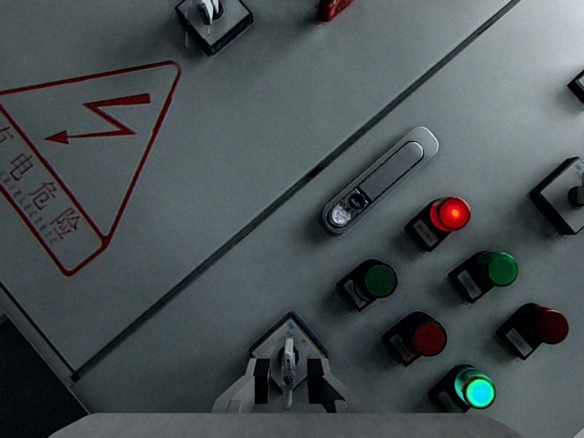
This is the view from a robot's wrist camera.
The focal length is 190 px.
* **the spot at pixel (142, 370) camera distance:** 6.3 inches.
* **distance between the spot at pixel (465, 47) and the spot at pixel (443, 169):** 4.5 inches.
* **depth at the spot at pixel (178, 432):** 3.0 inches.
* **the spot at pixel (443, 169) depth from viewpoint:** 6.6 inches.
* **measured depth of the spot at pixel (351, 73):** 6.6 inches.
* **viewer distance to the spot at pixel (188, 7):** 6.4 inches.
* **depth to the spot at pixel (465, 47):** 6.7 inches.
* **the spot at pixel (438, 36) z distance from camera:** 6.7 inches.
